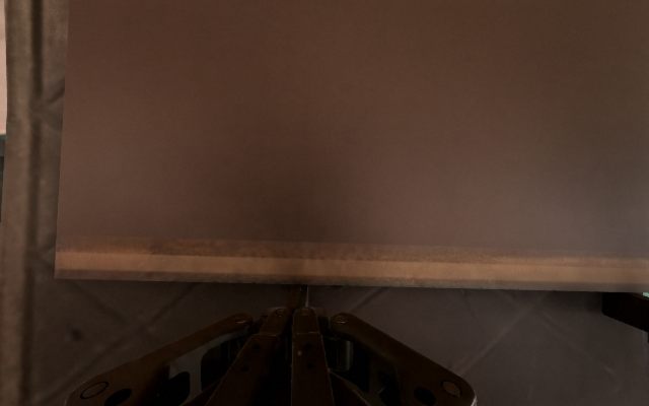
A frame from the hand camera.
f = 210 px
Find out if the point at (529,120) is farther than 24 cm from the camera
Answer:
No.
distance from camera to the point at (402,73)? Answer in a sentence.
Answer:
The depth at the point at (402,73) is 15.0 cm.
depth from camera for the point at (547,125)
Answer in a sentence.
Answer:
The point at (547,125) appears at a camera distance of 15.3 cm.
Less than 40 cm from the camera: is that where the point at (471,62) is?
Answer:
Yes.
Looking at this photo, what's the depth of the point at (490,154)? Answer in a sentence.
Answer:
In camera coordinates, the point at (490,154) has a depth of 15.2 cm.
